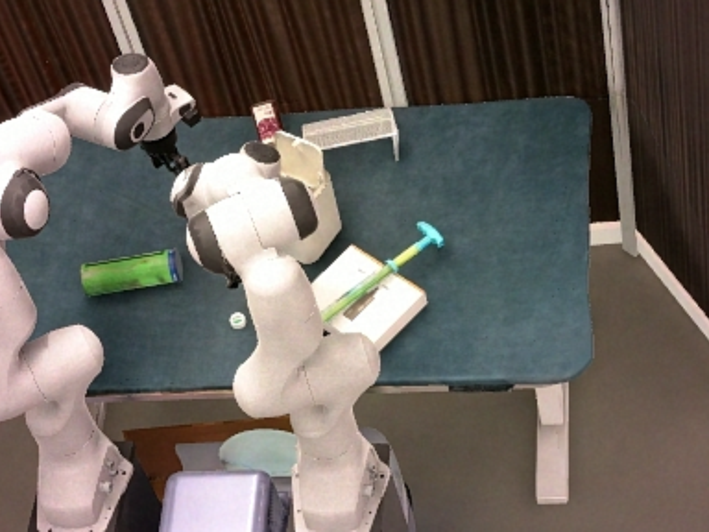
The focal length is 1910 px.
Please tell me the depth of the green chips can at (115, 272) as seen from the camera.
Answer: Looks like 12.7 ft.
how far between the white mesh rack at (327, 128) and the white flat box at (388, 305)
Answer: About 1.6 ft.
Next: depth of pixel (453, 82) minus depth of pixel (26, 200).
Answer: Roughly 3.3 ft farther from the camera.
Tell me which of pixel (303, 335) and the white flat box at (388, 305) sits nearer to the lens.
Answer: Going with pixel (303, 335).
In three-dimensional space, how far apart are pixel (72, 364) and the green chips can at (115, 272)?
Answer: Straight line: 1.8 ft.
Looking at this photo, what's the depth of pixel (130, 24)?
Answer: It's roughly 13.5 ft from the lens.
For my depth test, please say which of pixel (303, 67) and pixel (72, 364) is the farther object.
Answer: Probably pixel (303, 67).
